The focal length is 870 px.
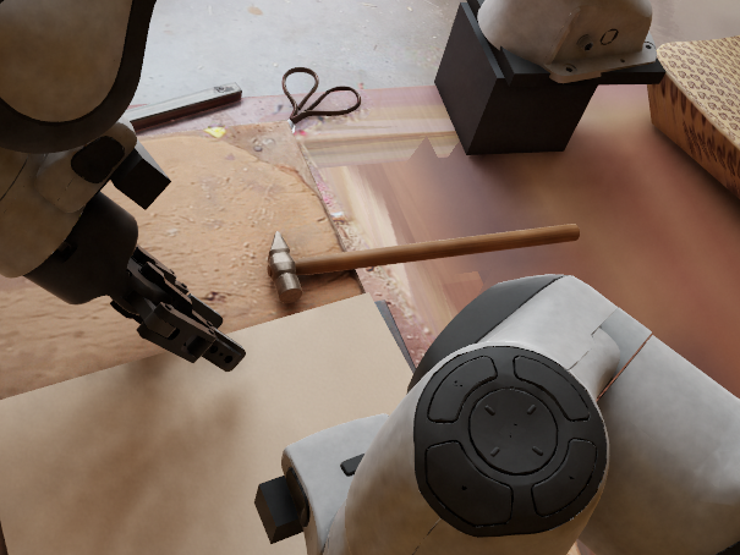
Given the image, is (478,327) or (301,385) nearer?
(478,327)

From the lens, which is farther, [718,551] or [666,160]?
[666,160]

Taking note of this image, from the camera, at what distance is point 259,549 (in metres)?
0.597

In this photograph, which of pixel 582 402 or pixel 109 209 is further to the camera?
pixel 109 209

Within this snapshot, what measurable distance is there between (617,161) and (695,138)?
105mm

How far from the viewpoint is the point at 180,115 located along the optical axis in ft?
3.394

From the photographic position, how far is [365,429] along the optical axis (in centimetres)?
46.2

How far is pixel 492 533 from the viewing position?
0.290 meters

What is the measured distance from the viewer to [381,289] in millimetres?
935

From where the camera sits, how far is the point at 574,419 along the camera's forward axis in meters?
0.307

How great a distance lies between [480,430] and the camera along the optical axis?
0.301 metres

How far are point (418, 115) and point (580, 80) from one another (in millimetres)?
218

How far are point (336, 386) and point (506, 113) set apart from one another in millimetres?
503

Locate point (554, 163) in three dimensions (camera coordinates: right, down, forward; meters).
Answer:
(0.239, -0.148, 1.119)

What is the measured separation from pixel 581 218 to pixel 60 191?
2.293ft

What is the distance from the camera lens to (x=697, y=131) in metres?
1.123

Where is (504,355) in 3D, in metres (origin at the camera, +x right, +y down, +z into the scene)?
(0.049, 0.029, 0.319)
